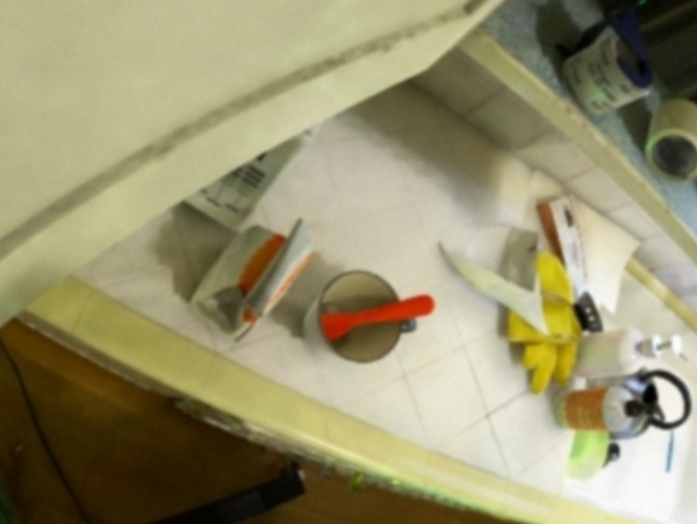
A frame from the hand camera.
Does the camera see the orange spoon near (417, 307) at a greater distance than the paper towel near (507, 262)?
No
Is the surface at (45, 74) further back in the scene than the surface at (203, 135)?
No
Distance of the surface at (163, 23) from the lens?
10.4 cm
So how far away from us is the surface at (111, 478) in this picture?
122.5 cm
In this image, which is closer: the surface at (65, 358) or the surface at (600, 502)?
The surface at (600, 502)
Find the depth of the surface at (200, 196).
52.7 cm
